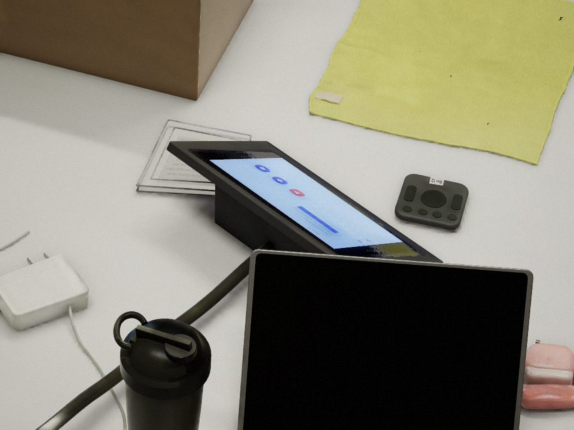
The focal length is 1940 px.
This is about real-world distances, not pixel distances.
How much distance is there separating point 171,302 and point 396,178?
0.364 meters

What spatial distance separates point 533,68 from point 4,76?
0.717 metres

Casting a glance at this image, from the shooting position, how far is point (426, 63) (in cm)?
265.1

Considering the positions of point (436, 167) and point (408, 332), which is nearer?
point (408, 332)

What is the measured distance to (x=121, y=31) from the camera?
8.281 ft

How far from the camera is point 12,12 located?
256.1cm

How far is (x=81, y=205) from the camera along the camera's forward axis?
2409 mm

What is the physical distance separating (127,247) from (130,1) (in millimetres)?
337

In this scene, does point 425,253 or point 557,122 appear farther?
point 557,122

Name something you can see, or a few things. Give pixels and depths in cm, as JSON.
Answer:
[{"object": "white power adapter", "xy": [37, 300], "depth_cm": 224.6}, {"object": "thin cable", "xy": [90, 356], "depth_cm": 222.1}, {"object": "thick dark cable", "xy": [107, 383], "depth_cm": 214.2}, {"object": "black shaker bottle", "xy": [152, 359], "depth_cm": 192.0}]

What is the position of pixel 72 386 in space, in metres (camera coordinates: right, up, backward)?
(-0.243, -0.193, -2.193)

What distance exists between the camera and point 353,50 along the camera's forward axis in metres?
2.653

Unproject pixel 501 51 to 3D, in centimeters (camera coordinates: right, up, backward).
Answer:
(29.6, 22.6, -267.9)

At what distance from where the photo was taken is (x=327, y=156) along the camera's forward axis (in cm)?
250.4

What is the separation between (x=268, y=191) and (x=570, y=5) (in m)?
0.673

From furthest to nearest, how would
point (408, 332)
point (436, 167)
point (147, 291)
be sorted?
point (436, 167) → point (147, 291) → point (408, 332)

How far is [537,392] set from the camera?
7.225 feet

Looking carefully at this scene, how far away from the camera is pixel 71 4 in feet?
8.267
